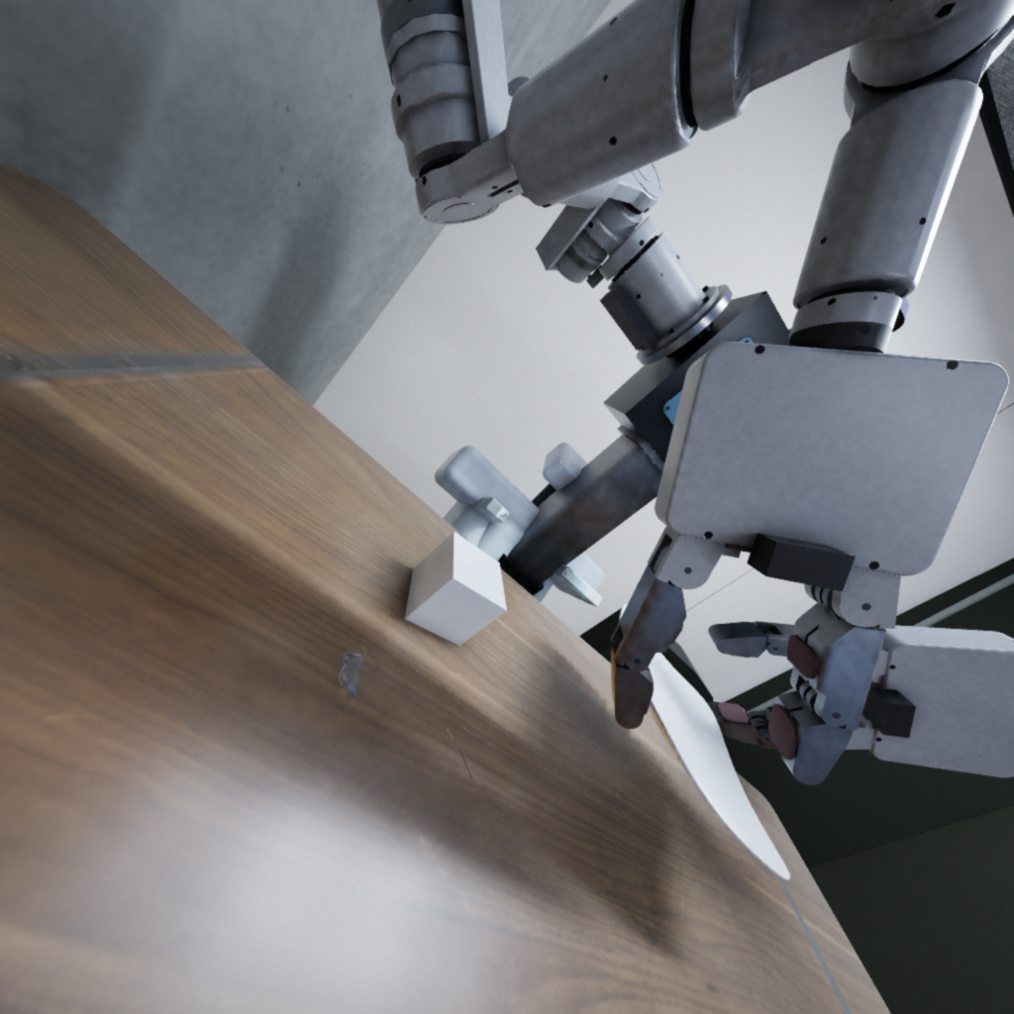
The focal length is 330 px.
the white cube grasp width - 97 millimetres
true distance the white cube at (x=452, y=597) to the white plate at (x=684, y=724) - 321 millimetres
the white cube z-depth - 288 millimetres
